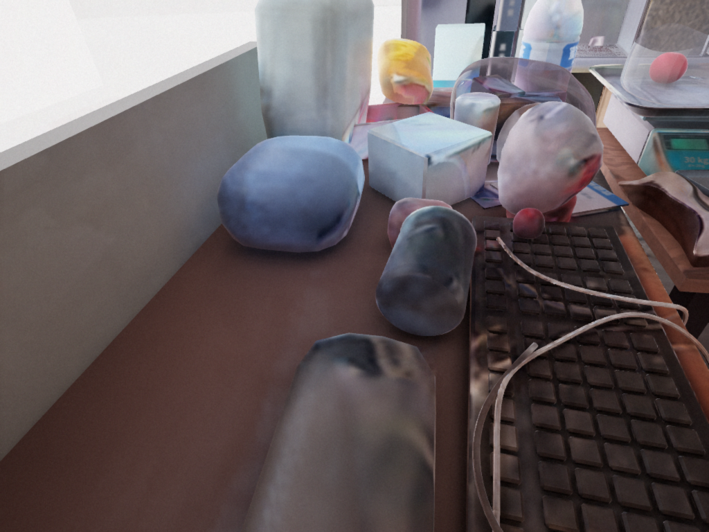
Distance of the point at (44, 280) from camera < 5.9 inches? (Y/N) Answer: N
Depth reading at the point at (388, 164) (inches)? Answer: 19.5
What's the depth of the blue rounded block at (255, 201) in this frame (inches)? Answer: 15.5
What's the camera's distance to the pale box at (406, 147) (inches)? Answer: 17.9
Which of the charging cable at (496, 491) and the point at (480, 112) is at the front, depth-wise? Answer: charging cable at (496, 491)
